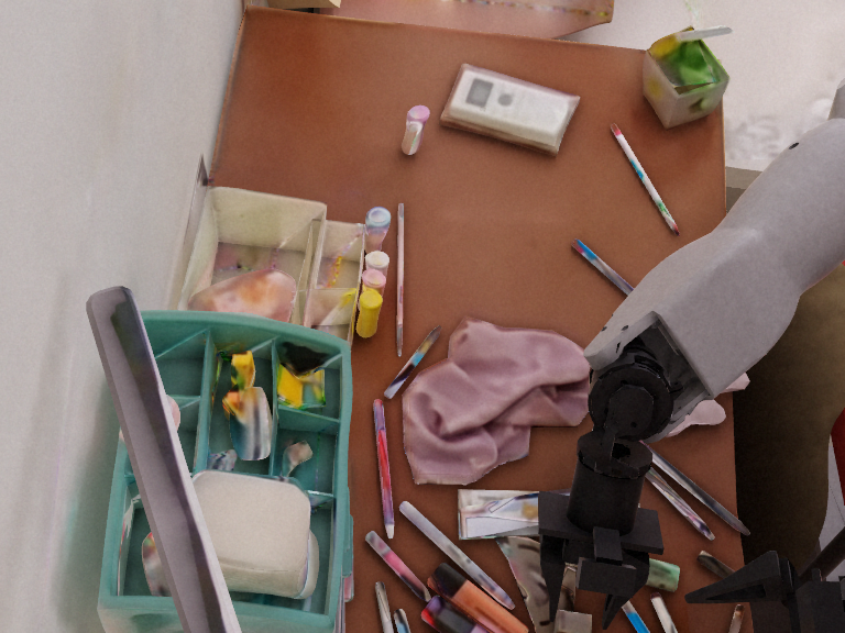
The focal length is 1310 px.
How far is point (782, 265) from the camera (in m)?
1.07
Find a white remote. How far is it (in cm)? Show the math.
Pixel: (474, 110)
Edge pixels: (451, 93), (567, 127)
Apparent size = sqrt((567 - 451)**2 + (127 - 93)**2) = 121 px
Physical size ~ 13.2 cm
Depth = focal length * physical size / apparent size = 1310 * 13.2 / 121 = 142.9 cm
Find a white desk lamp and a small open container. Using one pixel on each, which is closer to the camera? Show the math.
White desk lamp: at (149, 421), depth ~ 80.5 cm
Small open container: at (700, 76), depth ~ 142.6 cm
Comparison: 80.5 < 142.6
Closer to the camera: white desk lamp
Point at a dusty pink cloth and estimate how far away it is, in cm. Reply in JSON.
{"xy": [469, 396], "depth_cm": 125.4}
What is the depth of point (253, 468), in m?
1.00
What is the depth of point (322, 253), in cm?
132.5
